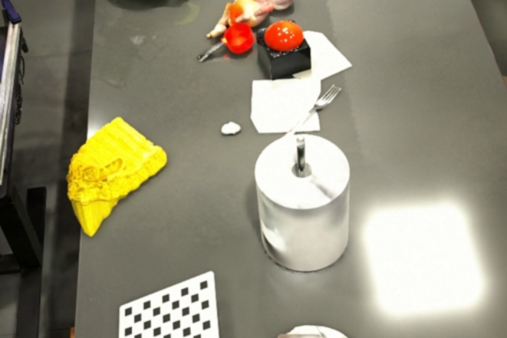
object width the white napkin located at (277, 106) (metres)	0.14
measured depth of the yellow cloth located at (90, 187) (metres)	1.77
